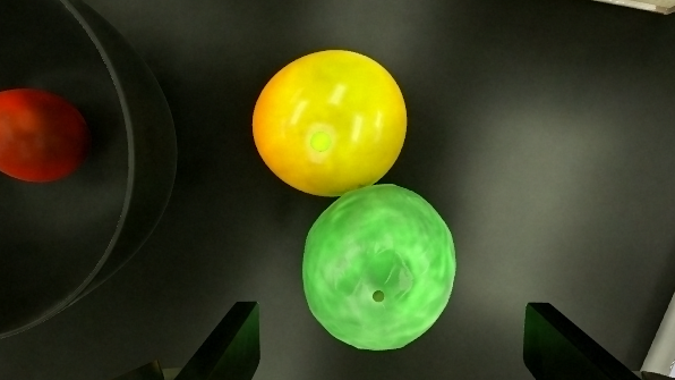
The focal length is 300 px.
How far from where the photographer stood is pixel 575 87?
0.554 ft

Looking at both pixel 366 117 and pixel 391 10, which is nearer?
pixel 366 117

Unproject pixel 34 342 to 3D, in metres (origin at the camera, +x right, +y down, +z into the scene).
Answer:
(-0.200, 0.100, 0.219)

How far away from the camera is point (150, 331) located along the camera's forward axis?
212 mm

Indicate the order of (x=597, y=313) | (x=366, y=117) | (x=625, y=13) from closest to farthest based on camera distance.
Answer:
(x=366, y=117)
(x=625, y=13)
(x=597, y=313)

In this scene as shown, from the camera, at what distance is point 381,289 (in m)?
0.117

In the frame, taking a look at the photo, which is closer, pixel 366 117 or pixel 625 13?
pixel 366 117

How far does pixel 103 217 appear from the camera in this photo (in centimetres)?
19.6

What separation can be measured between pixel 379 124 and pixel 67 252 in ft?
0.649

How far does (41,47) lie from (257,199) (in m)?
0.146

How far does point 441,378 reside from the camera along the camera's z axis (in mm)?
201

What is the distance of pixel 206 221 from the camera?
0.652 ft

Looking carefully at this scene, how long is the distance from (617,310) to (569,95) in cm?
14.4

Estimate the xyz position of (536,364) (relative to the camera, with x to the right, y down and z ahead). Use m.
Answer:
(0.060, 0.053, 0.088)

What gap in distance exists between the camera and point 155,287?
20.7cm

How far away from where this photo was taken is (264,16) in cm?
17.9

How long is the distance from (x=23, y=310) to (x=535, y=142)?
28.6 cm
